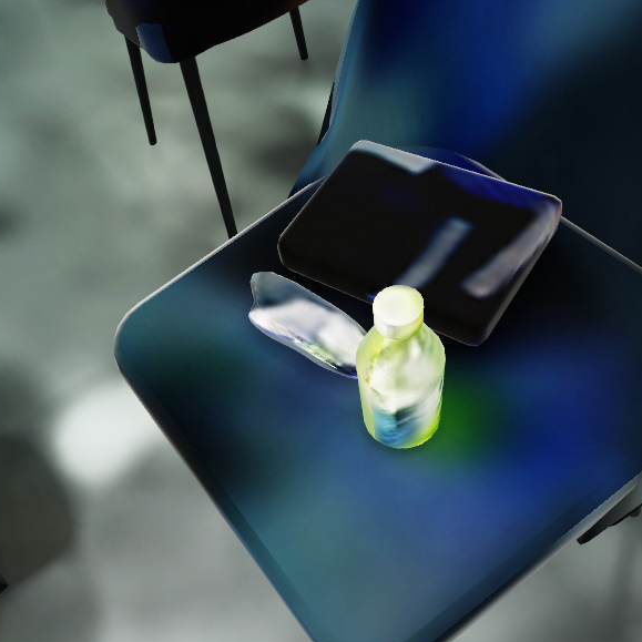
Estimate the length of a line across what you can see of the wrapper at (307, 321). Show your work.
Real size ≈ 5.3 cm
Edges: (292, 348), (321, 298)
Size in pixels = sqrt((321 - 292)^2 + (348 - 298)^2) = 58 px
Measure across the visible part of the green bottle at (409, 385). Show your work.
Real size ≈ 6.1 cm
Edges: (359, 387), (443, 384)
Size in pixels = sqrt((443 - 359)^2 + (387 - 384)^2) = 84 px
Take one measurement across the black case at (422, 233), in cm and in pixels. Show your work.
Real size ≈ 21.7 cm
Edges: (318, 189), (526, 277)
Size in pixels = sqrt((526 - 318)^2 + (277 - 189)^2) = 226 px
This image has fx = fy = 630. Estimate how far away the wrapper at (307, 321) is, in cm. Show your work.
Depth = focal length * real size / size in pixels = 630 * 5.3 / 58 = 57.6 cm
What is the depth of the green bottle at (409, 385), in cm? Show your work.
Depth = focal length * real size / size in pixels = 630 * 6.1 / 84 = 45.8 cm
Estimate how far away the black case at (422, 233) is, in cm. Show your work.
Depth = focal length * real size / size in pixels = 630 * 21.7 / 226 = 60.5 cm
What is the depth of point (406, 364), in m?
0.430
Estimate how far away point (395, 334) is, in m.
0.408
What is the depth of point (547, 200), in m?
0.564
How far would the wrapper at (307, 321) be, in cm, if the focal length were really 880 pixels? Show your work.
Depth = focal length * real size / size in pixels = 880 * 5.3 / 58 = 80.4 cm
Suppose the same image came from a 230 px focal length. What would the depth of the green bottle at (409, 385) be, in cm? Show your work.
Depth = focal length * real size / size in pixels = 230 * 6.1 / 84 = 16.7 cm
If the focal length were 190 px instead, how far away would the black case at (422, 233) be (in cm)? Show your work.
Depth = focal length * real size / size in pixels = 190 * 21.7 / 226 = 18.2 cm
